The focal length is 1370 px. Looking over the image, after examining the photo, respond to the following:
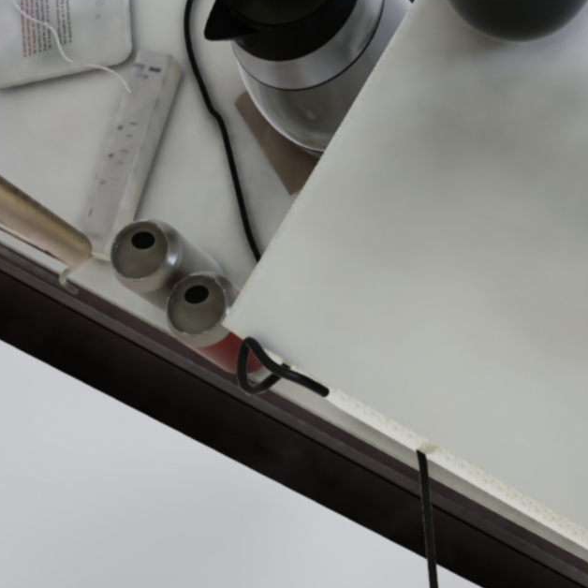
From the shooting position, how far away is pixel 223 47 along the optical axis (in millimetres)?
1356

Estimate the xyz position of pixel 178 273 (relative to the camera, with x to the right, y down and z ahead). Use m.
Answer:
(-0.099, -0.017, 1.185)

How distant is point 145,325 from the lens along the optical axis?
2.148 m

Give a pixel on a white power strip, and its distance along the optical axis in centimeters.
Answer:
[133,166], 131.4 centimeters

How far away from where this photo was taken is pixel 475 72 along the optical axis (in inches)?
36.31

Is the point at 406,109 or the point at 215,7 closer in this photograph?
the point at 406,109

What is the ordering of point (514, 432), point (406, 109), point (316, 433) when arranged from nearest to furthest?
point (514, 432) → point (406, 109) → point (316, 433)

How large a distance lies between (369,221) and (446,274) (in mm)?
66

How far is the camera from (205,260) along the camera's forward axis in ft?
4.062

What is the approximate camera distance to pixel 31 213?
714mm

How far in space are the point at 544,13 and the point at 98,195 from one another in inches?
22.95

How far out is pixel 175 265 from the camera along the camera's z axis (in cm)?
117.8

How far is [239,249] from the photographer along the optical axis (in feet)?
4.229

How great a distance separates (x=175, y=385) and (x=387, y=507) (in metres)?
0.389

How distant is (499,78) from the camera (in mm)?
916

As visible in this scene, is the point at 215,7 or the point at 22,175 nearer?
the point at 215,7

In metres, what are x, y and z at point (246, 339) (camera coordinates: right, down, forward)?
(-0.031, 0.030, 0.915)

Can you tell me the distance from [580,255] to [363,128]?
17.6 cm
